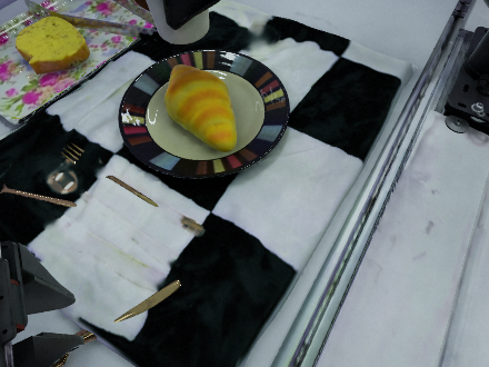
I'd like to know the width of the yellow bread slice.
Answer:
0.097 m
0.04 m: is the yellow croissant seen at (215,116) wider than that? True or false?
Answer:
True
how far apart the copper knife seen at (130,313) and the yellow croissant seen at (215,116)
Answer:
Somewhere around 0.228 m.
The yellow bread slice seen at (50,51) from the metal utensil seen at (19,192), distance?
Answer:
About 0.230 m, straight-line.
How far is the yellow croissant seen at (215,116) from me, looking through this camera?
Answer:
Around 0.390 m.
